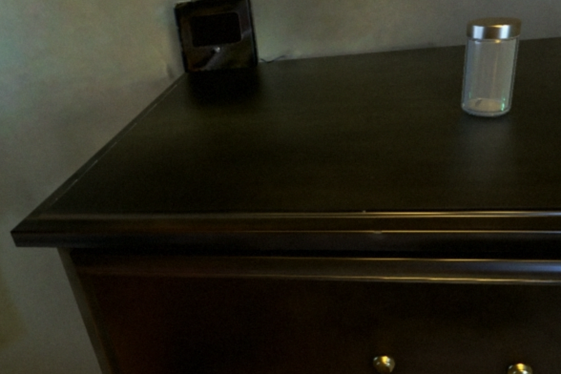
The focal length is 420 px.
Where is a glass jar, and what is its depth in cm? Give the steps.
Position in the image: (489, 93)
Endpoints: (486, 116), (492, 40)
Span in pixels = sqrt((492 - 486)**2 + (116 - 40)**2) = 76 px
Real span ~ 7.4 cm
Depth = focal length * real span / span in pixels = 420 * 7.4 / 76 = 40.9 cm
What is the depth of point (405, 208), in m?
0.294
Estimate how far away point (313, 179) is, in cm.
34.6
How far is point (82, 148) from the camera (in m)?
0.909
